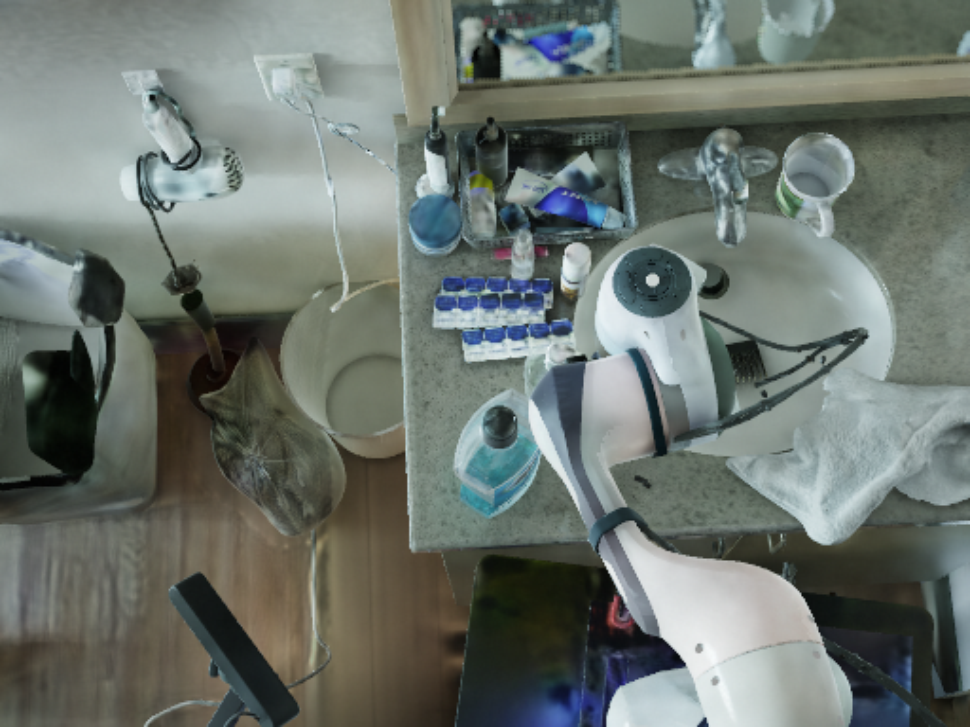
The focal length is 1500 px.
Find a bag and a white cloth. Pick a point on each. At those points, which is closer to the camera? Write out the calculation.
Bag: at (298, 481), depth ≈ 264.3 cm
White cloth: at (821, 479), depth ≈ 187.2 cm
Comparison: 187.2 < 264.3
Answer: white cloth
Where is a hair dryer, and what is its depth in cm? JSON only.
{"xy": [203, 171], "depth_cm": 200.5}
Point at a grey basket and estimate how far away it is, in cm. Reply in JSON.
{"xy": [614, 173], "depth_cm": 203.5}
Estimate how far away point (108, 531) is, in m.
2.816
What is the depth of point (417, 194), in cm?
202.5
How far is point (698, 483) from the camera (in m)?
1.915
